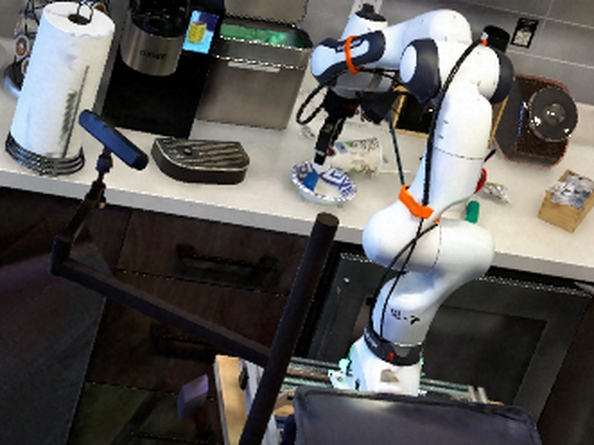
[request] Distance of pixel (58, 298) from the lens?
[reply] That's 13.5 ft.
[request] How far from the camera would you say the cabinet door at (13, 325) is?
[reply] Estimated at 13.5 ft.
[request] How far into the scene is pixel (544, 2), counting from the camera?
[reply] Approximately 15.0 ft.
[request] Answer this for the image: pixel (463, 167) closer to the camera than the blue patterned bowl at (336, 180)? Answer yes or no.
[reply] Yes.
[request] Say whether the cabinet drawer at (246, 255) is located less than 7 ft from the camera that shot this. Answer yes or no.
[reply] No.
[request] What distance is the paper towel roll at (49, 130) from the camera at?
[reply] The paper towel roll at (49, 130) sits about 12.7 ft away.
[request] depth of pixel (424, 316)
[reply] It's roughly 11.8 ft from the lens.
